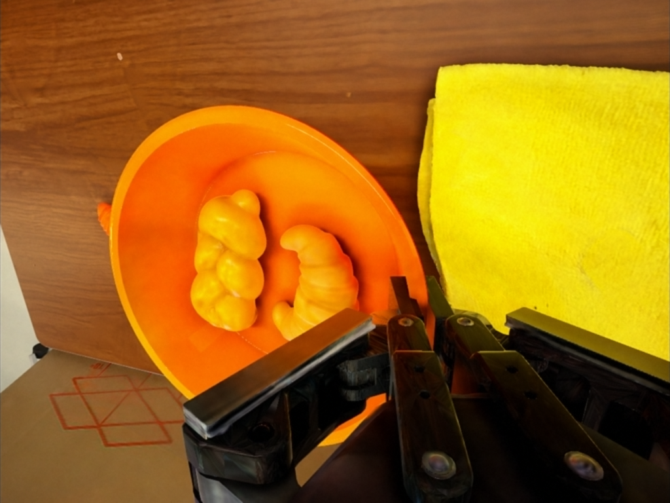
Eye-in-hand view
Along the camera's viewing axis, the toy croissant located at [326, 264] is 180 mm out.
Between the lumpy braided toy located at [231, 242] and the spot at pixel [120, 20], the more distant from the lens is the spot at pixel [120, 20].
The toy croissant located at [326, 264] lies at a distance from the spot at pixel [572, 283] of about 127 mm.
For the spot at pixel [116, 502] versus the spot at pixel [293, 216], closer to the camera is the spot at pixel [293, 216].
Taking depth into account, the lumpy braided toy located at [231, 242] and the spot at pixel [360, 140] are 98 mm apart.
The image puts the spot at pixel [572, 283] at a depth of 200 mm.
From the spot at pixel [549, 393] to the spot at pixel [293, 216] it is 142 mm.
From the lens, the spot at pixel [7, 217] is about 366 mm away.
